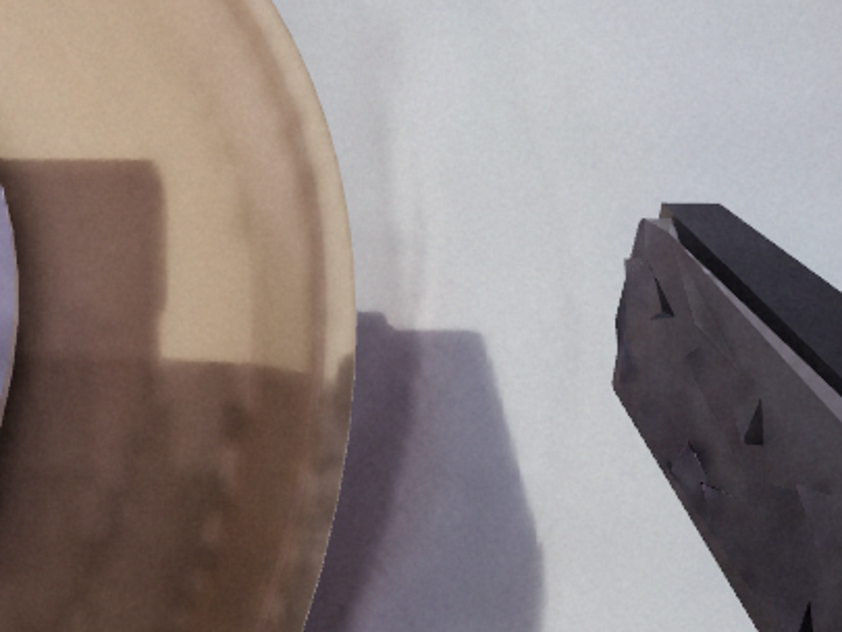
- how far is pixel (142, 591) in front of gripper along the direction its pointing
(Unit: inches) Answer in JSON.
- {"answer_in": 1.3}
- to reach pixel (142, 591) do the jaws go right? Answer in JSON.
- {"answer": false}
